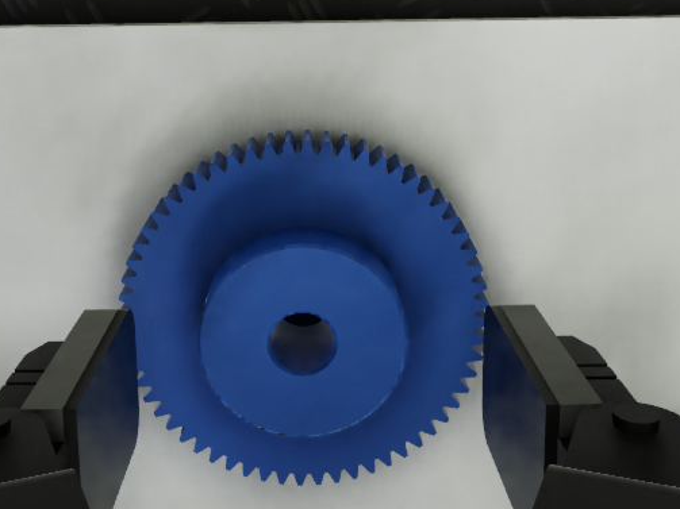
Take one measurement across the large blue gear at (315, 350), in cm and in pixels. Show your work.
True size ≈ 6.1 cm
Edges: (268, 133), (342, 470)
Apparent size = √((342 − 268)² + (470 − 133)²) = 345 px
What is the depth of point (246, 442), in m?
0.176
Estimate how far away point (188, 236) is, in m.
0.168
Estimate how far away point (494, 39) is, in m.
0.170
